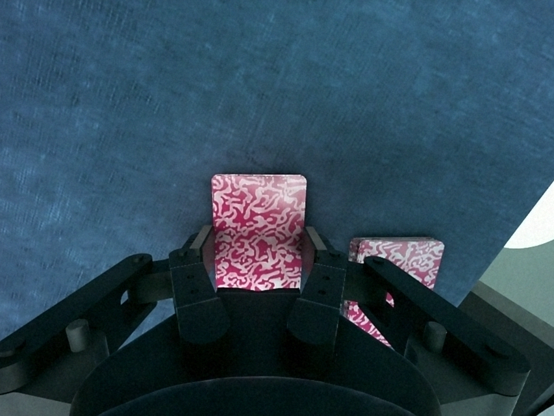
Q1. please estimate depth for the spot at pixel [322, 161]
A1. 15.6 cm

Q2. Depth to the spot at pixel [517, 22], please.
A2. 14.4 cm

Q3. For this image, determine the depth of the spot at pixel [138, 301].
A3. 10.0 cm

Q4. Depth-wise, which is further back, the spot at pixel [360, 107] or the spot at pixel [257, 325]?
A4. the spot at pixel [360, 107]

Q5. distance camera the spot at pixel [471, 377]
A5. 6.6 cm

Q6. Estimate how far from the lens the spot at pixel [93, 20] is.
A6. 12.4 cm

